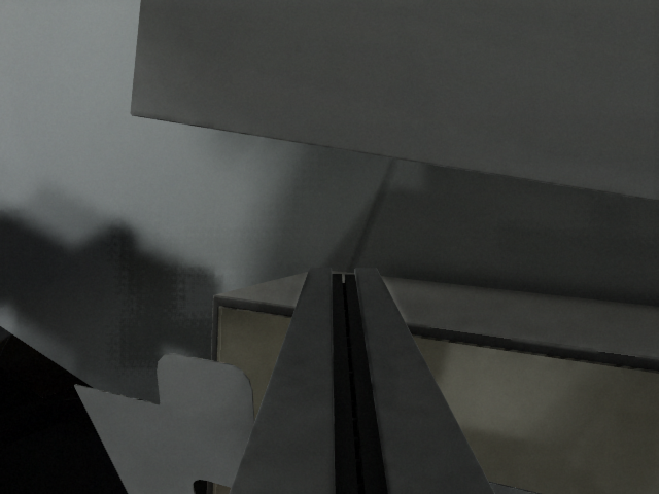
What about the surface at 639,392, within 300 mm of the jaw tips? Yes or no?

Yes

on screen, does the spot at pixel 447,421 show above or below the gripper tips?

Below

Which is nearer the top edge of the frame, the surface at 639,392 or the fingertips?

The fingertips

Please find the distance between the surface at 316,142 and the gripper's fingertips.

44 mm

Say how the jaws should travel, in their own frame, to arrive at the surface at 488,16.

Right: 29 mm / up: 59 mm / forward: 15 mm

